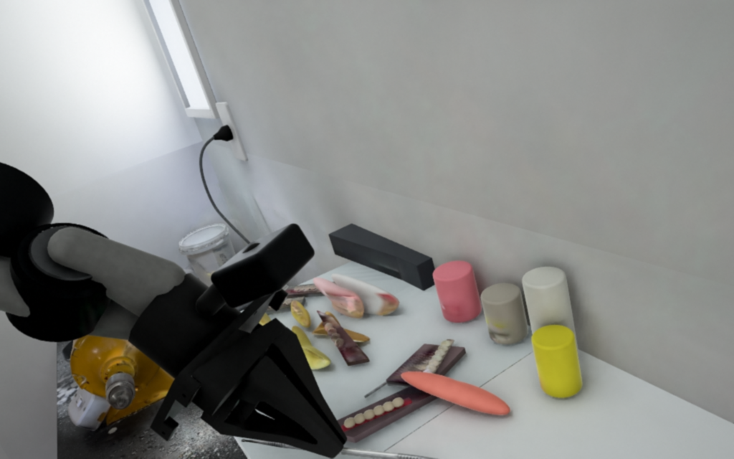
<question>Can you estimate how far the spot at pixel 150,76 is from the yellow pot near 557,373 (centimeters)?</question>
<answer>123.3 cm</answer>
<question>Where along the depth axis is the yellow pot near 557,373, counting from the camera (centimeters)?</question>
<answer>36.4 cm</answer>
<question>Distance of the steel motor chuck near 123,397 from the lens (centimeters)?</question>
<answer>77.7 cm</answer>
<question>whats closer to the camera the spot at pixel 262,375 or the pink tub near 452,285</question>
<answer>The spot at pixel 262,375</answer>
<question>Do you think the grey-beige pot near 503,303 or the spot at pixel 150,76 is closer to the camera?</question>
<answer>The grey-beige pot near 503,303</answer>
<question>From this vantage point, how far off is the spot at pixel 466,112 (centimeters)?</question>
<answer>41.7 cm</answer>
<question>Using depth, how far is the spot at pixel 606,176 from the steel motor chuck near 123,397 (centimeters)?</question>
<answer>71.6 cm</answer>
